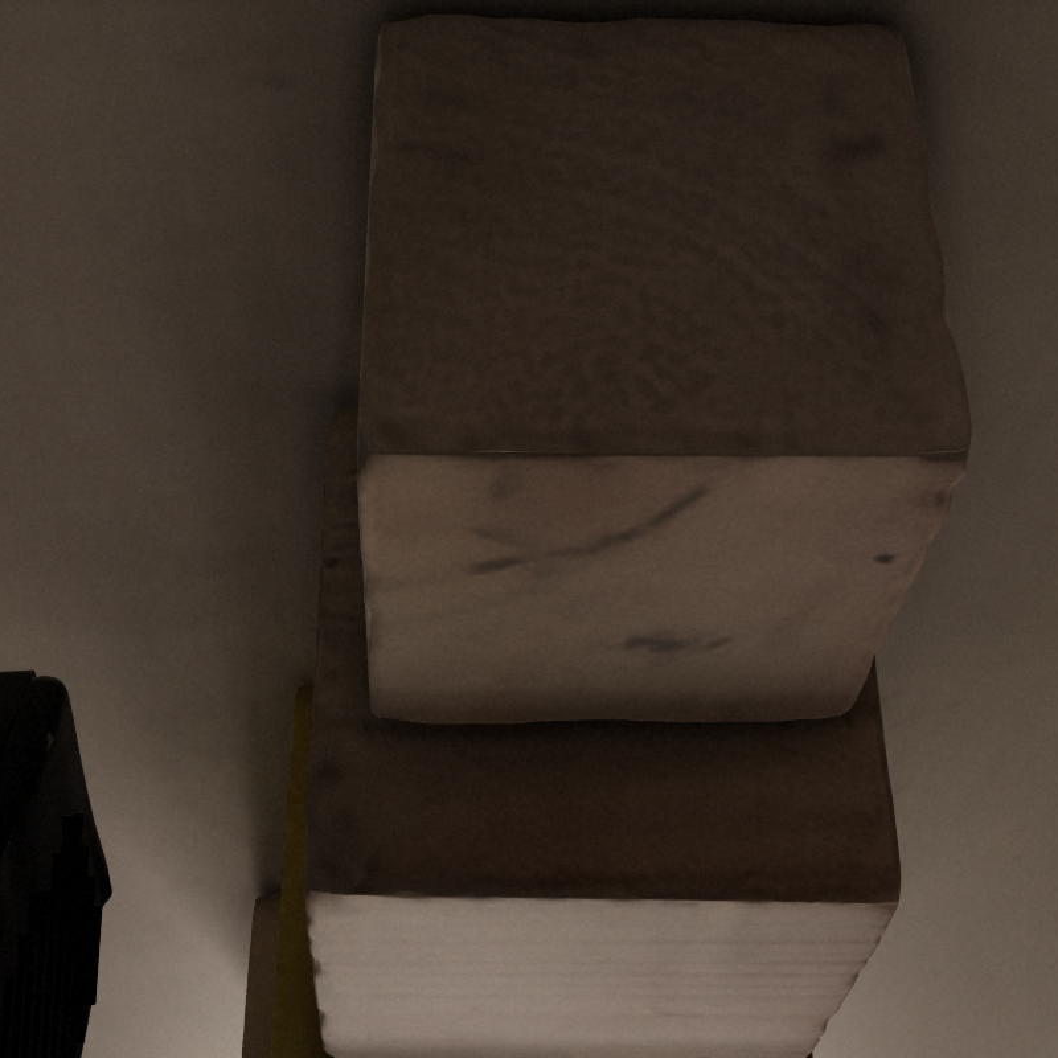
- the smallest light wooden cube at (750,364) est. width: 40mm
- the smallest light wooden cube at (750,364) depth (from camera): 130mm
